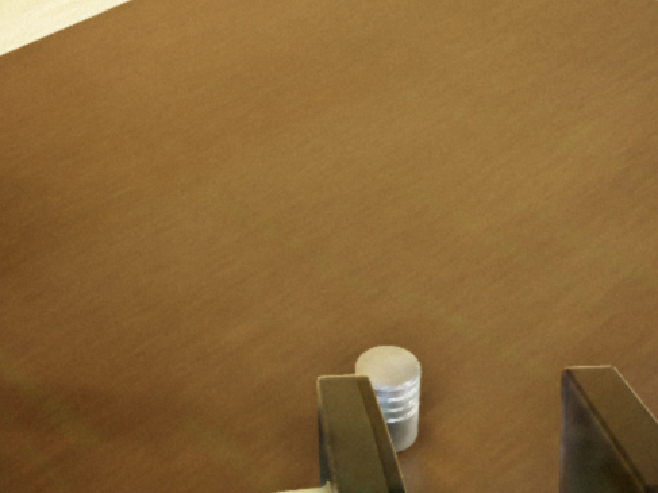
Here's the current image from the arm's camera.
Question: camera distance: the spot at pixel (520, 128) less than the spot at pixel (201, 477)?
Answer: No.

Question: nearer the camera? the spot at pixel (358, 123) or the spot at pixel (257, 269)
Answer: I'd say the spot at pixel (257, 269).

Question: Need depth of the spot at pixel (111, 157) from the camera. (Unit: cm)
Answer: I'd say 29.6 centimeters.

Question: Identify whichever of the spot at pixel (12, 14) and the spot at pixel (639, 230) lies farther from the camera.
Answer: The spot at pixel (12, 14), by depth.

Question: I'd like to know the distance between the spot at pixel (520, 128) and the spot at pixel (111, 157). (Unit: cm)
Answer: Close to 9.9 centimeters.

